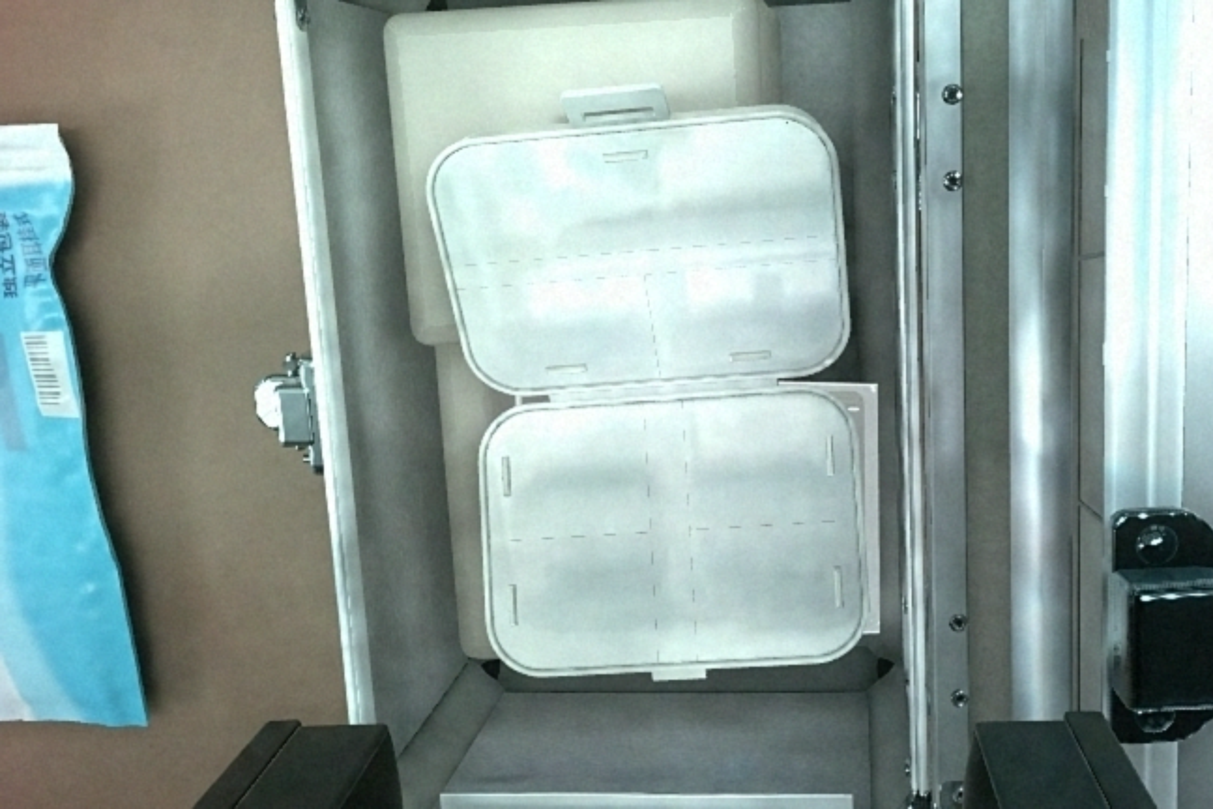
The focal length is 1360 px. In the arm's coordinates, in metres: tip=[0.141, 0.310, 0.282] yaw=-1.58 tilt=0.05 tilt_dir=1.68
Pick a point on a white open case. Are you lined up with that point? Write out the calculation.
White open case: at (613, 227)
Spot straight below the gripper: (778, 416)
Error right in the image ≈ -0.041 m
Error up in the image ≈ 0.056 m
Image right, in the arm's axes = (cos(yaw), sin(yaw)) = (cos(-1.58), sin(-1.58)) = (-0.009, -1.000)
Image up, in the arm's axes = (-sin(yaw), cos(yaw)) = (1.000, -0.009)
Move = error right × image right + error up × image up = -0.041 × (-0.009, -1.000) + 0.056 × (1.000, -0.009) = (0.056, 0.040) m
Target = tip + move = (0.141, 0.310) + (0.056, 0.040) = (0.197, 0.350) m
Distance to move = √(0.056² + 0.040²) = 0.069 m
Lined up (within 0.02 m)? 0.069 ≥ 0.02, so no
